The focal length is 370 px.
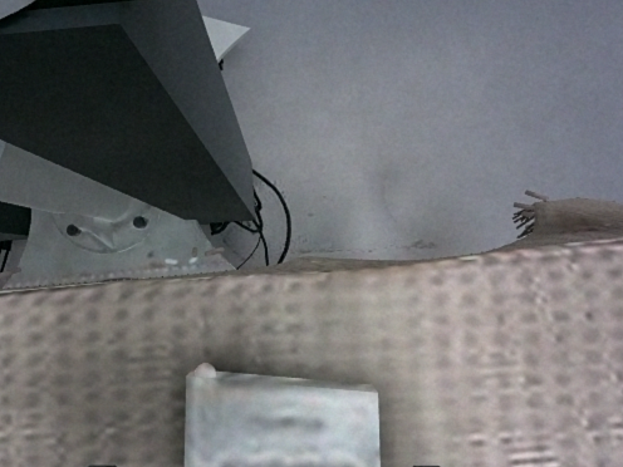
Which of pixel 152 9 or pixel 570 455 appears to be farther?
pixel 152 9

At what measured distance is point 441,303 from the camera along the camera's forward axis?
0.150 m

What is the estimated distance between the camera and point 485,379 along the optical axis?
14.9cm

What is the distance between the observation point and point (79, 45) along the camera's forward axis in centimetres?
16.3

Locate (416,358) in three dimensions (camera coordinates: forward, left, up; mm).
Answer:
(148, -40, -48)

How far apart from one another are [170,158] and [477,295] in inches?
11.46

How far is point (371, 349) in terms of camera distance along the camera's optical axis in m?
0.147

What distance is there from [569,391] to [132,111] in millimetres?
270

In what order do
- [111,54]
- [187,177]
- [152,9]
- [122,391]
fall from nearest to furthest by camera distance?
[122,391] → [111,54] → [152,9] → [187,177]

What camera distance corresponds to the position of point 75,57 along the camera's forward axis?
171 mm

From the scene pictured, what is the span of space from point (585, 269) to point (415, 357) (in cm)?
7.5

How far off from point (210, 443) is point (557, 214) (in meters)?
0.291

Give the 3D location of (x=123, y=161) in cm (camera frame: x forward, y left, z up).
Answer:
(33.4, 17.7, 6.7)

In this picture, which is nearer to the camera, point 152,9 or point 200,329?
point 200,329

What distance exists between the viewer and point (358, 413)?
0.136m

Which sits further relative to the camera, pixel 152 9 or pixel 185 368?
pixel 152 9

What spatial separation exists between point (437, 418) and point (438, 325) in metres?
0.035

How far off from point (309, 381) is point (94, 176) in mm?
344

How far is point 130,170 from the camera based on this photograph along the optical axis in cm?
36.4

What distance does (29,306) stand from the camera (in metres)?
0.140

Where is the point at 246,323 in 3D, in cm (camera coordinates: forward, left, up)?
(14.4, 2.6, -3.5)

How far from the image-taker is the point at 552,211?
313 mm

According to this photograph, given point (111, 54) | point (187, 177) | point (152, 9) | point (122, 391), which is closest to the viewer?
point (122, 391)
